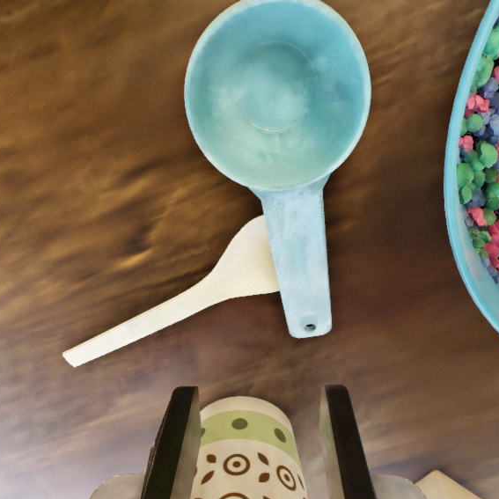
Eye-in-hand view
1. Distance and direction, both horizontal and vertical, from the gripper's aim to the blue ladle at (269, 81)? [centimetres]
Right by 0.3 centimeters, up by 8.8 centimeters
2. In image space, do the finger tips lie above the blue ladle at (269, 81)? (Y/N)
N
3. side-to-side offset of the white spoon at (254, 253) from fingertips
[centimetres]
Left by 0.4 centimeters
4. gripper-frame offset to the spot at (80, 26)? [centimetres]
Left by 6.8 centimeters, up by 10.6 centimeters, forward by 8.2 centimeters
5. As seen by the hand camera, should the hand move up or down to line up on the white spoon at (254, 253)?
Up
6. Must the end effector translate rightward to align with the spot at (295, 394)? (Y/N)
Y
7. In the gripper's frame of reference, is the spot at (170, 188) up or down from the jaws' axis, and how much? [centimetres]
Up by 4.5 centimeters
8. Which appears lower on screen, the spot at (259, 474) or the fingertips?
The spot at (259, 474)
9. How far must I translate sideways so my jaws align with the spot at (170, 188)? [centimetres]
Left by 4.0 centimeters
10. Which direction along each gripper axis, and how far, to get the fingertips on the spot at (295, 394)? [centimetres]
Right by 1.7 centimeters, down by 7.0 centimeters, forward by 7.7 centimeters
